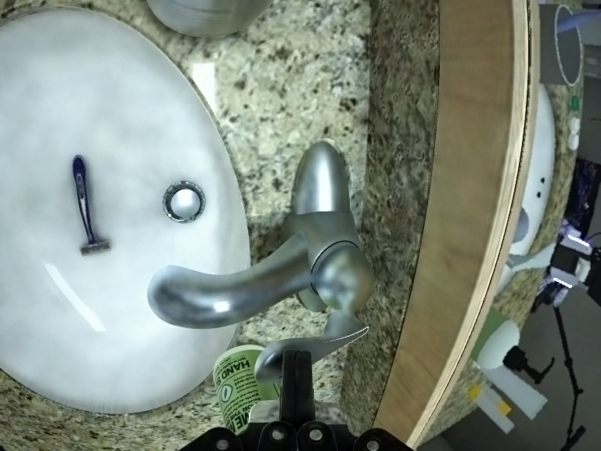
Input: Please give distance of the faucet located at 354,286 from the tap located at 242,294. Give it in metres.
Output: 0.069 m.
Input: the tap located at 242,294 further than 0.3 m from cam
Output: No.
Input: What depth would a depth sensor at the camera report for the sink drain located at 191,203 (metres)?
Output: 0.365 m.
Input: depth from camera for the razor located at 92,243
Give it in metres.
Output: 0.312 m.
Input: camera distance: the spot at 532,96 less than the spot at 426,135?
Output: Yes.
